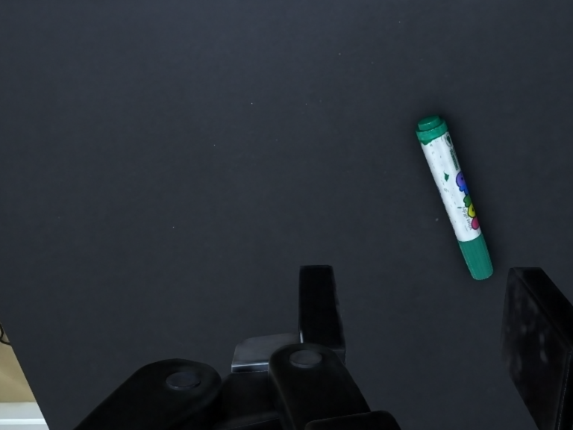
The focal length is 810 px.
The straight-line distance between pixel (34, 413) and the green white marker pen near (439, 153) is 58.4 inches.
Of pixel (489, 413) and the green white marker pen near (439, 153), the shallower in depth is the green white marker pen near (439, 153).
The picture puts pixel (4, 175) at a depth of 24.7 inches.
Looking at pixel (421, 76) and pixel (34, 413), the one further back is pixel (34, 413).
Relative to the camera, pixel (528, 51) sits at a depth of 19.3 inches.
The distance from the camera to pixel (410, 319) comes out to 23.4 inches.
